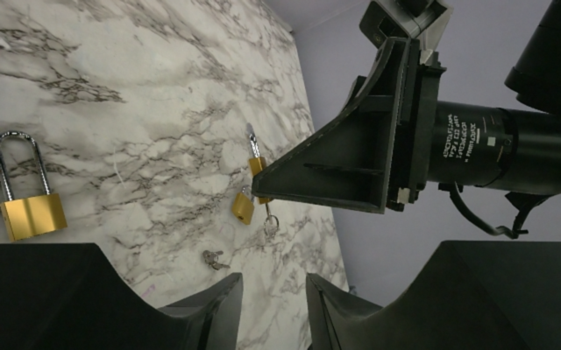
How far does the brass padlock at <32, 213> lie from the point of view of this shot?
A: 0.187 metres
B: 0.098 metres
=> A: 0.187 metres
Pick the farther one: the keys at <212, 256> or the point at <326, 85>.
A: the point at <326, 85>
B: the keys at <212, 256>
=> A: the point at <326, 85>
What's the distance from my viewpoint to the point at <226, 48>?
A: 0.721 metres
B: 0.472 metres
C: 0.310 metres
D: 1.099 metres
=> B: 0.472 metres
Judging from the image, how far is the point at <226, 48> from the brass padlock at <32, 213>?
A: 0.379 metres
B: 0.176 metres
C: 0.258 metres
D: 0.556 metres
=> A: 0.379 metres
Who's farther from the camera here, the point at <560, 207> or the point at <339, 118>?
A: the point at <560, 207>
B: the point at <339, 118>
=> A: the point at <560, 207>
